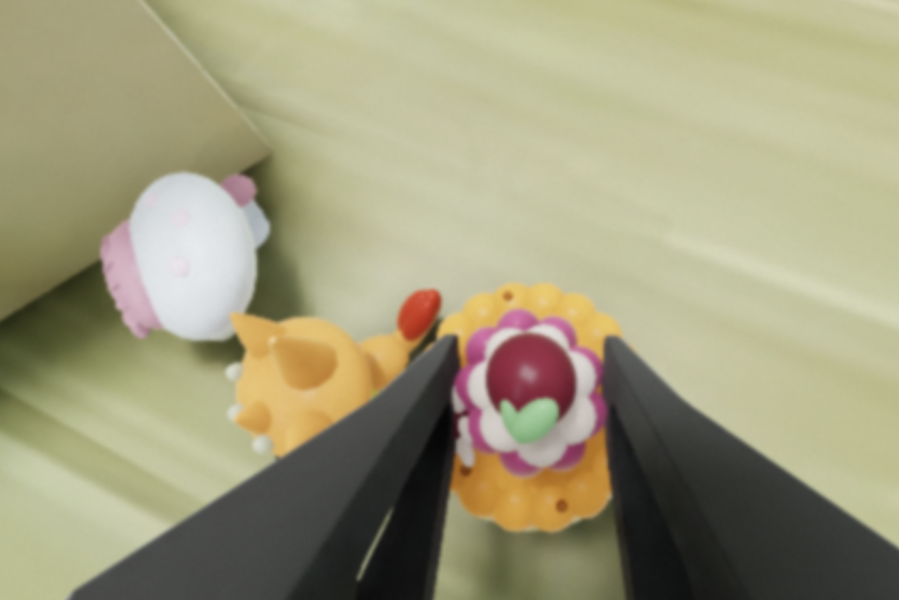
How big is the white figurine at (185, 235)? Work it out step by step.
True size ≈ 4.5 cm
Edge pixels: (185, 174), (185, 338)
Size in the image = 338 - 174 = 164 px
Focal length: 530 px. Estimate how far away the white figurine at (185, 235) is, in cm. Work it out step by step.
Depth = focal length · true size / size in the image = 530 · 4.5 / 164 = 14.5 cm
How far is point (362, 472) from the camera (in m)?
0.06
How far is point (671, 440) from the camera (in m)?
0.07
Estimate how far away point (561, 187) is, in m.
0.19
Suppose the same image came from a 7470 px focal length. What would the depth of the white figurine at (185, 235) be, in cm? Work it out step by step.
Depth = focal length · true size / size in the image = 7470 · 4.5 / 164 = 205.0 cm
